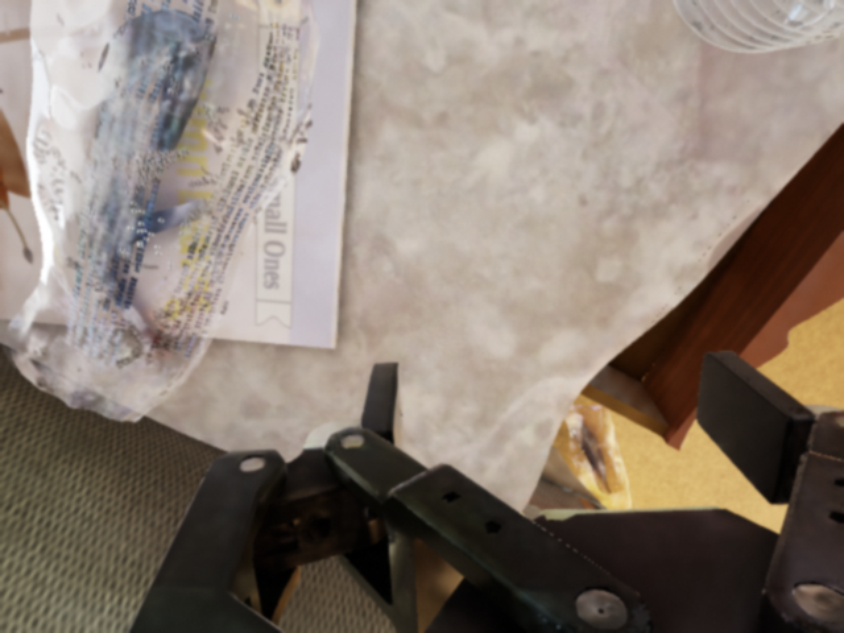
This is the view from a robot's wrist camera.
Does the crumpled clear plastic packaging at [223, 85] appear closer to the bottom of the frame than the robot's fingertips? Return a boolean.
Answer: false
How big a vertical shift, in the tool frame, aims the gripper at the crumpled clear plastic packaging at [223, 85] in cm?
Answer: 8.0 cm up
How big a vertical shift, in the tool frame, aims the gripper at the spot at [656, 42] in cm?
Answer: 9.6 cm up
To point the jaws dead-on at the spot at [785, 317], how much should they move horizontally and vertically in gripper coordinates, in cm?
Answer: 21.7 cm right, 6.4 cm down
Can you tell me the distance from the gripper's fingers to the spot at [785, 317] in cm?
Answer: 32.0 cm
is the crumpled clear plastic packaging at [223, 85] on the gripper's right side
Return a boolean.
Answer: false
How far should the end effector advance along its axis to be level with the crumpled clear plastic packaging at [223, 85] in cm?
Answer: 4.5 cm
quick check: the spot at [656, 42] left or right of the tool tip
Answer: right
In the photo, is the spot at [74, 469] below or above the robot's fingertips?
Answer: below
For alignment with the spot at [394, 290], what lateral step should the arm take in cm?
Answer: 4.8 cm left
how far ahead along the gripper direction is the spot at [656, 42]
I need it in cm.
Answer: 8.8 cm
